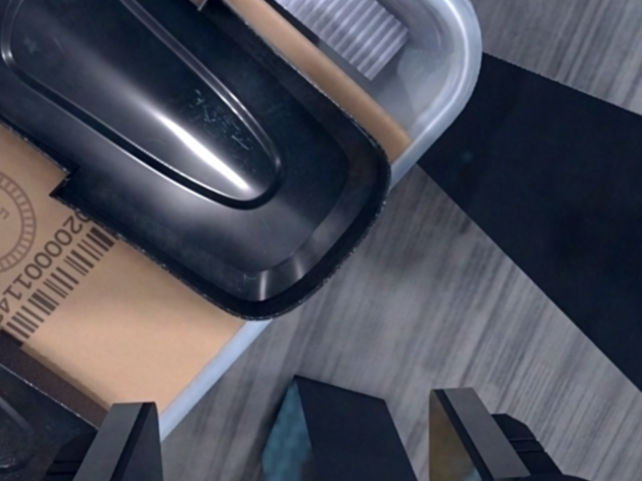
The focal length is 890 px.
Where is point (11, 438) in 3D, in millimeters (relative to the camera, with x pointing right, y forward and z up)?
(-205, 585, -131)

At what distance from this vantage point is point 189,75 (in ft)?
1.726

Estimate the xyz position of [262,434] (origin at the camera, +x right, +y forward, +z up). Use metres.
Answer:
(-0.084, 1.284, -0.282)

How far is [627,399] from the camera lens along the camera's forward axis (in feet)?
4.421

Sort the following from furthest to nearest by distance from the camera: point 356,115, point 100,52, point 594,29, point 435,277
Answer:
1. point 435,277
2. point 594,29
3. point 356,115
4. point 100,52

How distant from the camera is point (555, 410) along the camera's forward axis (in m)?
1.337

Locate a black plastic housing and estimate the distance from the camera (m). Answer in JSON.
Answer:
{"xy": [153, 92], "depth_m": 0.528}

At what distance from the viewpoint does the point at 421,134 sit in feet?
2.033

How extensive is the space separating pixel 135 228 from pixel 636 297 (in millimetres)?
305

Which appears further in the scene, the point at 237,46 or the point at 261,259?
the point at 261,259

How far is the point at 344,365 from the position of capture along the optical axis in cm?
126.6

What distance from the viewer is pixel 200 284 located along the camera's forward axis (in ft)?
1.763

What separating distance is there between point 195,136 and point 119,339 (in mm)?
144

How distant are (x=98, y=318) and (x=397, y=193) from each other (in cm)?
67.8

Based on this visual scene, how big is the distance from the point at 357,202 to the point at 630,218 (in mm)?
176

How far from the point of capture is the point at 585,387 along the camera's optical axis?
4.366ft

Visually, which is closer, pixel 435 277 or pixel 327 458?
pixel 327 458

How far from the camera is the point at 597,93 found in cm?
118.8
